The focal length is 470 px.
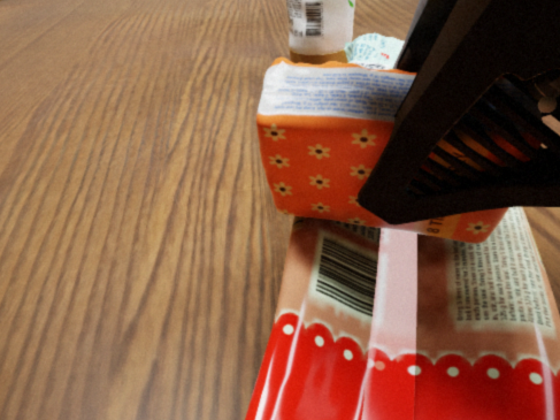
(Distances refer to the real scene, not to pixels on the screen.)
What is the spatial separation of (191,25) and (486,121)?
1.608 ft

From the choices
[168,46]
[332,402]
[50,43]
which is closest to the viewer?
[332,402]

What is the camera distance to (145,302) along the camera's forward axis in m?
0.187

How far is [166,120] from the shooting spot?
0.326 metres

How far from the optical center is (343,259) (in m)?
0.155

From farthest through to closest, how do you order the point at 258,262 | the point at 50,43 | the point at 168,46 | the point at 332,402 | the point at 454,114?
the point at 50,43
the point at 168,46
the point at 258,262
the point at 332,402
the point at 454,114

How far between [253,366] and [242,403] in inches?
0.53

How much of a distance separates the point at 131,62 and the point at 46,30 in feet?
0.746

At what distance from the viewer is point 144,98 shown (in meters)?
0.363

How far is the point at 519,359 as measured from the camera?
128 mm

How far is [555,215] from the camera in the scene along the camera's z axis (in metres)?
0.211

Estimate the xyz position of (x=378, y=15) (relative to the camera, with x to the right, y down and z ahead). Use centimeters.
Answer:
(10.5, -20.7, 49.7)

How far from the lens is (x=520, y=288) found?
0.143m

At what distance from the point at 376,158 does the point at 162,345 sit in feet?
0.333

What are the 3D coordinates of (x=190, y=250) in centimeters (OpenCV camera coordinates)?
(-4.0, 1.8, 21.1)

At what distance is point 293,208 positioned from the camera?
0.156m

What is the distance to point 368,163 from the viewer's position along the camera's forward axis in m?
0.131

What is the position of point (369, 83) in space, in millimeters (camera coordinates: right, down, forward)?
(24, -34, 125)

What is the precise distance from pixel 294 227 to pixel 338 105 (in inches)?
2.09

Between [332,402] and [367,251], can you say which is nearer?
[332,402]

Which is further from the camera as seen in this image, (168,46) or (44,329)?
(168,46)

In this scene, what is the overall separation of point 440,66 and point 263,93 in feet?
0.172

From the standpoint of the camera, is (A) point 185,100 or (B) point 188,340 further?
(A) point 185,100
